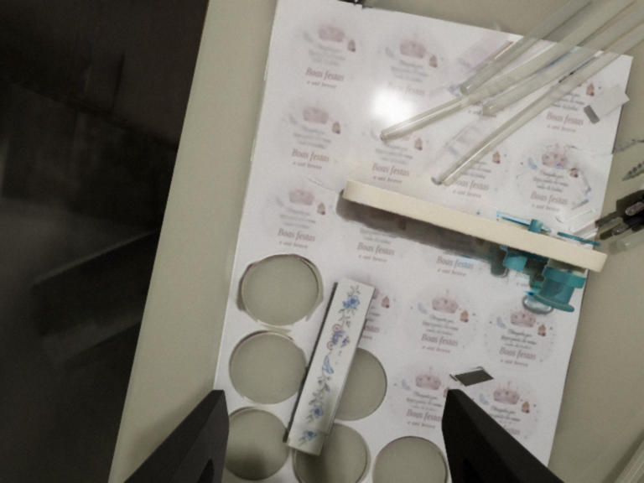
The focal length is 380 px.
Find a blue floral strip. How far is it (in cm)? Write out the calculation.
Location: (326, 374)
Edge pixels: (311, 426), (357, 281)
Span in pixels = √((357 − 311)² + (426 − 281)²) = 152 px
Physical span ≈ 8.8 cm
Depth = focal length × physical span ÷ span in pixels = 380 × 8.8 ÷ 152 = 22.0 cm
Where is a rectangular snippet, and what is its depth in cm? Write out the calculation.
Location: (600, 105)
Edge pixels: (594, 112), (623, 91)
Span in pixels = √((623 − 594)² + (112 − 91)²) = 36 px
Physical span ≈ 2.0 cm
Depth = focal length × physical span ÷ span in pixels = 380 × 2.0 ÷ 36 = 21.1 cm
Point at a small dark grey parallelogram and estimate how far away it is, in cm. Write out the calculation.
Location: (468, 376)
Edge pixels: (459, 380), (488, 374)
Span in pixels = √((488 − 459)² + (380 − 374)²) = 30 px
Physical span ≈ 1.8 cm
Depth = focal length × physical span ÷ span in pixels = 380 × 1.8 ÷ 30 = 22.8 cm
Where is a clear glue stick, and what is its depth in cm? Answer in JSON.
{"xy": [610, 56], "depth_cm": 21.6}
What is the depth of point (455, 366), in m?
0.231
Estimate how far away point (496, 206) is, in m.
0.227
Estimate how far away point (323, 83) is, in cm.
22.3
